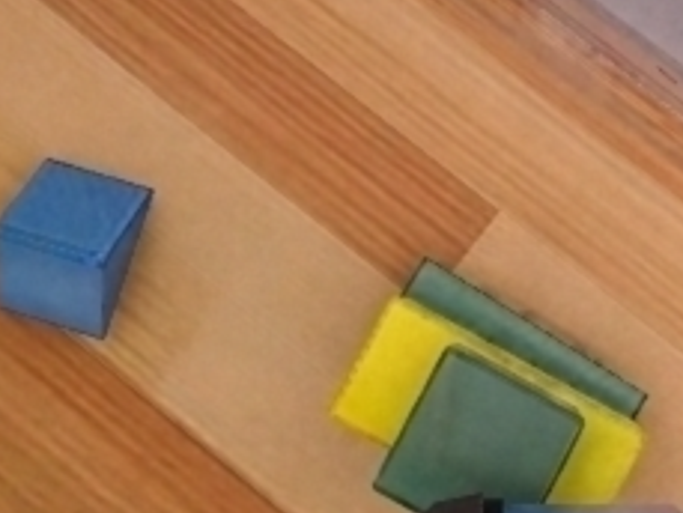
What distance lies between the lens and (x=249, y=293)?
33.0 centimetres

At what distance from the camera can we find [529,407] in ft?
0.767

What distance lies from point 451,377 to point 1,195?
0.502 feet

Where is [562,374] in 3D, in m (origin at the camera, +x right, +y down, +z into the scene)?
(0.050, 0.027, 0.291)

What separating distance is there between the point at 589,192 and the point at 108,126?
0.405 ft

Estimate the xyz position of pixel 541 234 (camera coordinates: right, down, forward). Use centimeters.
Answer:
(5.0, -0.5, 32.1)

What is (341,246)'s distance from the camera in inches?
12.91

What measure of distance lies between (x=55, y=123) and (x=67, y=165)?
0.040ft

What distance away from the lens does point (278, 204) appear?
331 millimetres

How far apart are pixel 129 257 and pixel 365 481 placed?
0.081 metres

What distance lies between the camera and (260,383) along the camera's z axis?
1.079 feet

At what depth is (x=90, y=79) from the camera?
0.339 m

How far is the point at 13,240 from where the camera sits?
1.048ft

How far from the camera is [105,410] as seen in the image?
1.096 feet
